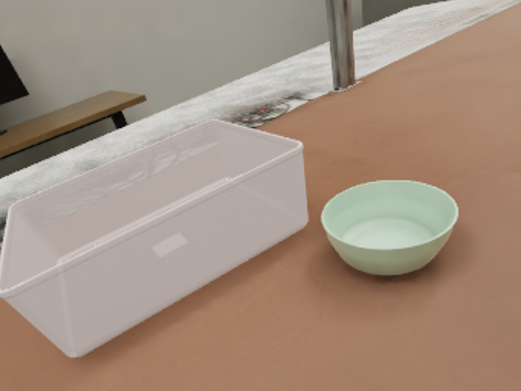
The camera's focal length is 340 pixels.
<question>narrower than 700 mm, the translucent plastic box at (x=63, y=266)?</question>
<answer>yes</answer>
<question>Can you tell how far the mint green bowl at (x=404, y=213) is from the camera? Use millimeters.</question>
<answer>approximately 368 mm</answer>
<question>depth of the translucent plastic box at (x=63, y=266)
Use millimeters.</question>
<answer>approximately 282 mm</answer>
